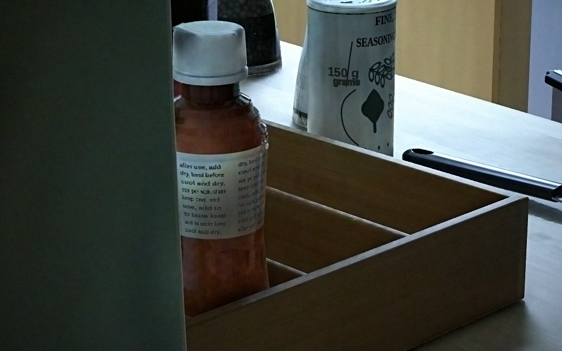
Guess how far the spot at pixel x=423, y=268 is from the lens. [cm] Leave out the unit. 65.8
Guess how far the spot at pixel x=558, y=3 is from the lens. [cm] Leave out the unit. 266.1
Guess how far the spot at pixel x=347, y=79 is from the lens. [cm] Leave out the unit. 83.2
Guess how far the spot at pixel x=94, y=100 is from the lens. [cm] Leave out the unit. 33.4
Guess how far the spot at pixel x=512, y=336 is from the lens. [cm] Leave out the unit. 67.9
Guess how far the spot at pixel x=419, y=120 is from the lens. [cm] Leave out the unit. 100.1
